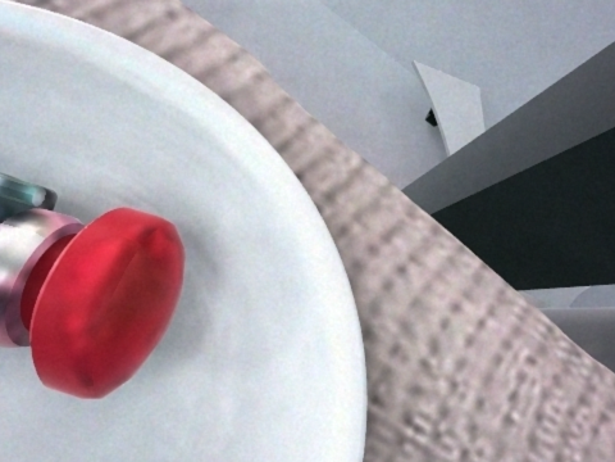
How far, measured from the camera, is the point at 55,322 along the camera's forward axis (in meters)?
0.069

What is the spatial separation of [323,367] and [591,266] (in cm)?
33.3

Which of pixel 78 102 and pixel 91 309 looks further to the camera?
pixel 78 102

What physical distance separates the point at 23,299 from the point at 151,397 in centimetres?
4.4

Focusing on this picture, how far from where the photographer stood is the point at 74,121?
106 millimetres

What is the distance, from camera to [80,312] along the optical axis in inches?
2.71

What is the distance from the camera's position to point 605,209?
267 mm

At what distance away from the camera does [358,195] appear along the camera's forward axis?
132 millimetres

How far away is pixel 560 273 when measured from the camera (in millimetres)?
362

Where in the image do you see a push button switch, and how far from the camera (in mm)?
(114, 309), 71 mm

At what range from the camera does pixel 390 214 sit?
0.133 metres

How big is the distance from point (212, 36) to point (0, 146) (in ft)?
0.226

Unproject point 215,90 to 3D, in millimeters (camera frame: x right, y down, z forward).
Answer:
(-29, -46, 129)

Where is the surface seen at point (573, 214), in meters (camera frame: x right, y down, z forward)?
(0.209, -0.013, 0.291)

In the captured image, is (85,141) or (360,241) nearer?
(85,141)

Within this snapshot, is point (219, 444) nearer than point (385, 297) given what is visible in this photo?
Yes

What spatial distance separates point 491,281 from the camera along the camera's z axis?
13.5cm

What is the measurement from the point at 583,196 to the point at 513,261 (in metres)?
0.140
